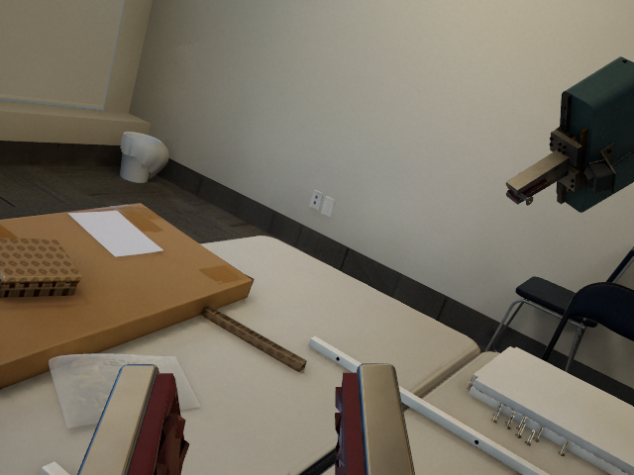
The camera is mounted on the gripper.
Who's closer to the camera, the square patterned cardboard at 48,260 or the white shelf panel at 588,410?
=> Between the square patterned cardboard at 48,260 and the white shelf panel at 588,410, the one that comes first in depth is the square patterned cardboard.
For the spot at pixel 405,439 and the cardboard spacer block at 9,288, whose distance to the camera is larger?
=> Depth comparison of the spot at pixel 405,439 and the cardboard spacer block at 9,288: the farther is the cardboard spacer block at 9,288.
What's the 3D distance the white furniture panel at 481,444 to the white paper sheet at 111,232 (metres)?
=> The real-world distance between the white furniture panel at 481,444 and the white paper sheet at 111,232 is approximately 0.707 metres.
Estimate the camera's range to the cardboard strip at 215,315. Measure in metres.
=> The z-distance from the camera to the cardboard strip at 215,315 is 1.053 metres.
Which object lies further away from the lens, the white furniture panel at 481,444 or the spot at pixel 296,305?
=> Of the white furniture panel at 481,444 and the spot at pixel 296,305, the one with the larger depth is the spot at pixel 296,305.
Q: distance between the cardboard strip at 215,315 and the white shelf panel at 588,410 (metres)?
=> The actual distance between the cardboard strip at 215,315 and the white shelf panel at 588,410 is close to 0.665 metres.
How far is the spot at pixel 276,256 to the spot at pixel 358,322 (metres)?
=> From the spot at pixel 276,256 to the spot at pixel 358,322 it is 0.304 metres.
